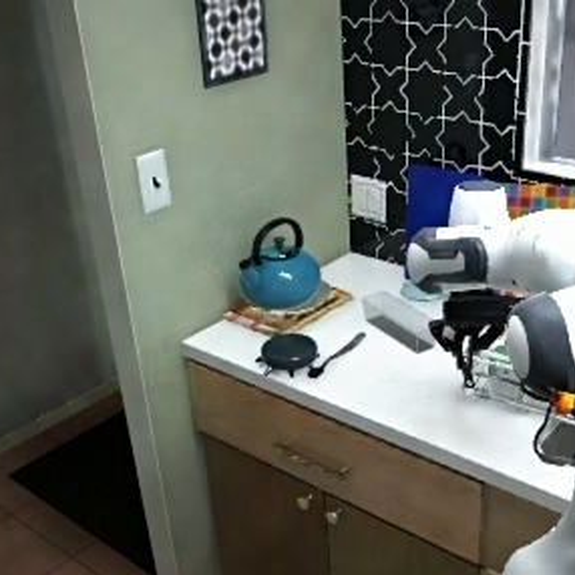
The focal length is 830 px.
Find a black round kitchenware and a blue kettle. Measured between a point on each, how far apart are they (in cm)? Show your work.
Black round kitchenware: at (282, 346), depth ≈ 185.6 cm
Blue kettle: at (298, 276), depth ≈ 194.9 cm
Difference across the image ≈ 16.6 cm
Depth difference = 194.9 − 185.6 = 9.3 cm
Total distance = √(difference across the image² + depth difference²) = √(16.6² + 9.3²) = 19.0 cm
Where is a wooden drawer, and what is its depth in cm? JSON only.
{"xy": [352, 451], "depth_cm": 171.6}
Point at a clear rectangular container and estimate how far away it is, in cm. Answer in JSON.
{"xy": [395, 326], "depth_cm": 189.2}
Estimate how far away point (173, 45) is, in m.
1.712
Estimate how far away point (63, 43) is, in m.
1.572
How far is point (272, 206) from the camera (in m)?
2.083
